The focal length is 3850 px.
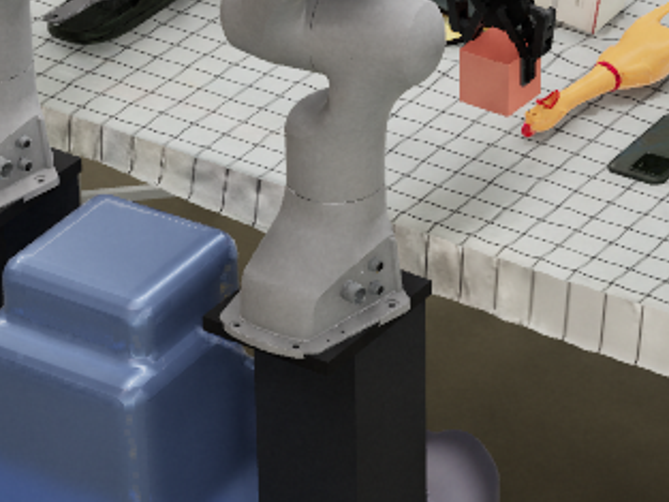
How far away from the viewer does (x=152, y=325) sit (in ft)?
14.08

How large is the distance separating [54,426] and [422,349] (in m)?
0.43

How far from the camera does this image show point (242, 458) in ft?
14.79

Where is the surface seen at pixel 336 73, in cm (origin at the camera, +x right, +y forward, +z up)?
(0.2, 412.3, 19.0)

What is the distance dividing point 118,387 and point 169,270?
0.15 metres

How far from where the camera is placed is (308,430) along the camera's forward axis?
4363 millimetres

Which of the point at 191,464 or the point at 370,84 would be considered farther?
the point at 191,464

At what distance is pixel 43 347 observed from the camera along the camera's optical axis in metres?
4.34

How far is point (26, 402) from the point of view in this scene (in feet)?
14.29

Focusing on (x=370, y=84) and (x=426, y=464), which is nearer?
(x=370, y=84)

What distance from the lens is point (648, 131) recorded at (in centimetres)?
462.9

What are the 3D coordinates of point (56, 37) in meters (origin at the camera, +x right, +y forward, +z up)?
(-0.350, 4.844, 0.269)

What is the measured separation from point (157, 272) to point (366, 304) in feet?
0.80

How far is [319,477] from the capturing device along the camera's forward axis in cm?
438.8

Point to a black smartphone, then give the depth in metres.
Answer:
(661, 161), 4.561 metres

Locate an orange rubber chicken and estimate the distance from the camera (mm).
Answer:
(657, 45), 4701 mm

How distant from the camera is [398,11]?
408.5cm

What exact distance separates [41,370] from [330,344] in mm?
344
